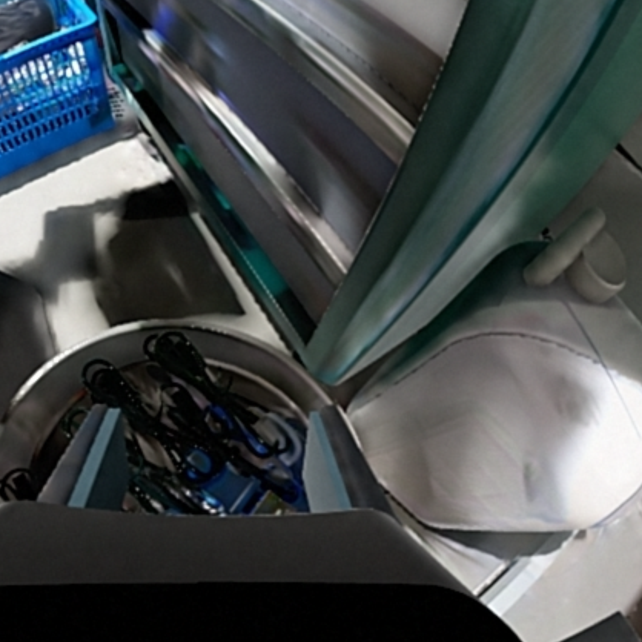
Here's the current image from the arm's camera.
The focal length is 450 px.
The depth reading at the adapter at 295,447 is 31 centimeters.
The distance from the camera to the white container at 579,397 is 29 centimeters.
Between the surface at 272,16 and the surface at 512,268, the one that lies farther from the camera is the surface at 512,268.
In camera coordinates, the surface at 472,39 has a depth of 15 centimeters.
